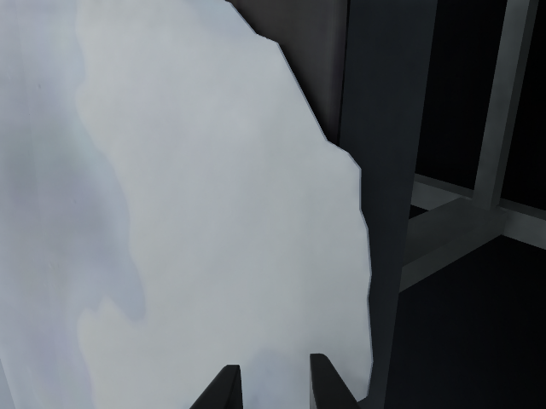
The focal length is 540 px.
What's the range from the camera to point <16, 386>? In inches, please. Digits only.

13.9

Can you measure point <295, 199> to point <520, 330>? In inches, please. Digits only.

35.4

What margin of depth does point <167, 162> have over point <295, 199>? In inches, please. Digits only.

1.5

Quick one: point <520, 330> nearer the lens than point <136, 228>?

No.

